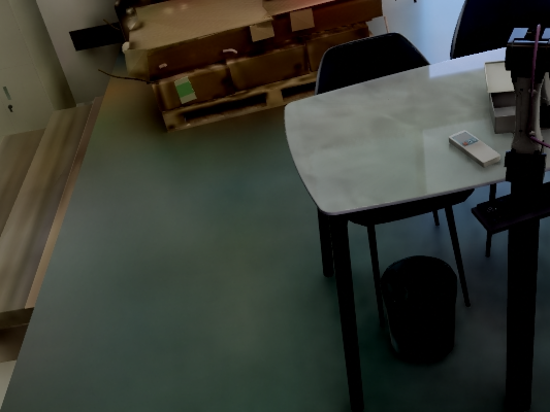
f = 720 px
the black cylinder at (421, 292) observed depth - 2.4 metres
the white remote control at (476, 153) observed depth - 1.9 metres
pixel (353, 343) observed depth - 2.1 metres
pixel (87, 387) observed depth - 2.5 metres
